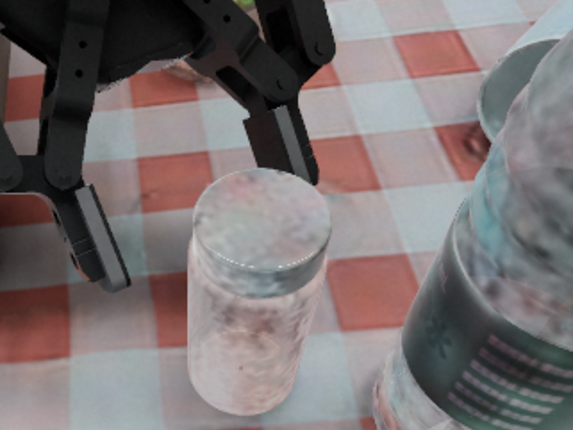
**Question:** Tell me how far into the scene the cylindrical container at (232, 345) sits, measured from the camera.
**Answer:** 0.237 m.

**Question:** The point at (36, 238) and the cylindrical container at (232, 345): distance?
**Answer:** 0.147 m.

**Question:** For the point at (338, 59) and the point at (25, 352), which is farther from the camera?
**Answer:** The point at (338, 59).

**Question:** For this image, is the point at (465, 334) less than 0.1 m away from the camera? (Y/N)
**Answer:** N.

